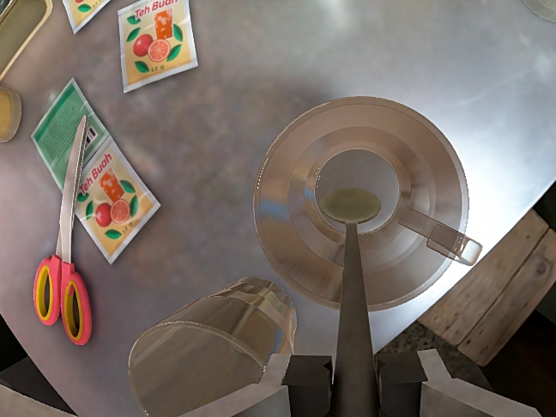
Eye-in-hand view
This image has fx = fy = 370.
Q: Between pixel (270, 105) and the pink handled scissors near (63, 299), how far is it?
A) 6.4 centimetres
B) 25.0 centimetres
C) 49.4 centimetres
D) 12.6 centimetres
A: B) 25.0 centimetres
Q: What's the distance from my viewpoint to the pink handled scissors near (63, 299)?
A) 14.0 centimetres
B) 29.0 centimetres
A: B) 29.0 centimetres
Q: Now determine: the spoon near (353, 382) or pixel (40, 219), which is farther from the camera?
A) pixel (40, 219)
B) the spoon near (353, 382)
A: A) pixel (40, 219)
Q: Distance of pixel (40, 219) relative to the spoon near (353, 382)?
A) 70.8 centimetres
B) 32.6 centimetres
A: B) 32.6 centimetres
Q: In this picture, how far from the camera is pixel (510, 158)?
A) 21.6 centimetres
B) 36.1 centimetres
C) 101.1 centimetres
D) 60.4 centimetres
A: A) 21.6 centimetres
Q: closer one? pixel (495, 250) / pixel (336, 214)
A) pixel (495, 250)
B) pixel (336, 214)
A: B) pixel (336, 214)
